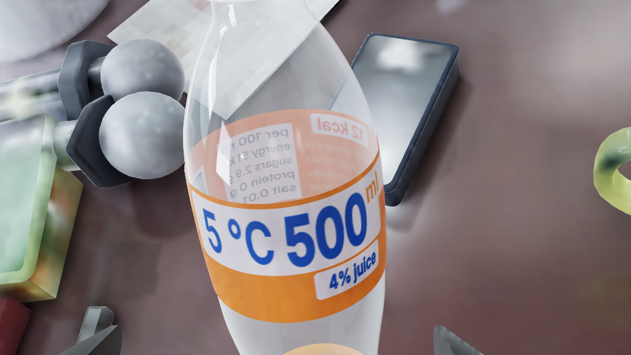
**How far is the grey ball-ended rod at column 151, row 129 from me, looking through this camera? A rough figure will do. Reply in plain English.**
I'd estimate 41 centimeters.

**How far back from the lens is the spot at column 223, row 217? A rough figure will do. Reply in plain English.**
I'd say 21 centimeters.

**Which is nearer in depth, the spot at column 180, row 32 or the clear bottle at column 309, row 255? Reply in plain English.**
The nearer one is the clear bottle at column 309, row 255.

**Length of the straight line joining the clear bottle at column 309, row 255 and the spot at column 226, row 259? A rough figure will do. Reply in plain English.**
Somewhere around 3 centimeters.

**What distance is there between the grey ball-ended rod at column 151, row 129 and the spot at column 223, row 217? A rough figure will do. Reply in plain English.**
Best guess: 21 centimeters.

